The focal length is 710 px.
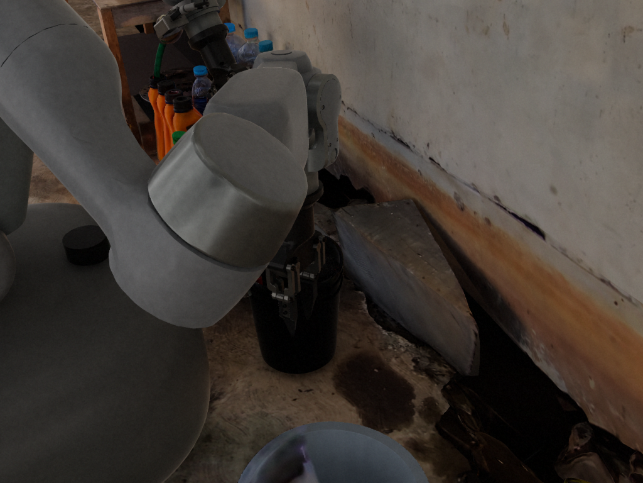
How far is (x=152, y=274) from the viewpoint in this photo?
0.42m

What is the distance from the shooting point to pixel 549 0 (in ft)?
2.77

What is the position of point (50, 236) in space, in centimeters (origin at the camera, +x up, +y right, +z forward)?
(0.7, -39.7, 104.2)

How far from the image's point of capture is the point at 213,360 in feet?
3.95

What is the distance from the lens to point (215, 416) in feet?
3.61

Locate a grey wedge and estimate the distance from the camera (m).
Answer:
(436, 302), 1.130 m

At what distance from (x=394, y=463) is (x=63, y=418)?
15.25 inches

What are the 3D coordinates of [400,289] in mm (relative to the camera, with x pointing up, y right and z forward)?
(-82, 136, 1214)

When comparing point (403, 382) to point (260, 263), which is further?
point (403, 382)

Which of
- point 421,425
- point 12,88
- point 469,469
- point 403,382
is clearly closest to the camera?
point 12,88

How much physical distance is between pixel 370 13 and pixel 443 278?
47.3cm

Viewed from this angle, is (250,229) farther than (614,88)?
No

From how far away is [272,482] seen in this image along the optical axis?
871 millimetres

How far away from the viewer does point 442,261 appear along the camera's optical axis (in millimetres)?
1154

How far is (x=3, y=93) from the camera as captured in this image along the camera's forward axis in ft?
1.50

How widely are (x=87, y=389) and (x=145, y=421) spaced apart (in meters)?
0.08

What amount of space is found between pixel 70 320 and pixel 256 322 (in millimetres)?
338

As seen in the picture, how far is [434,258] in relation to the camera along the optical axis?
1.16 m
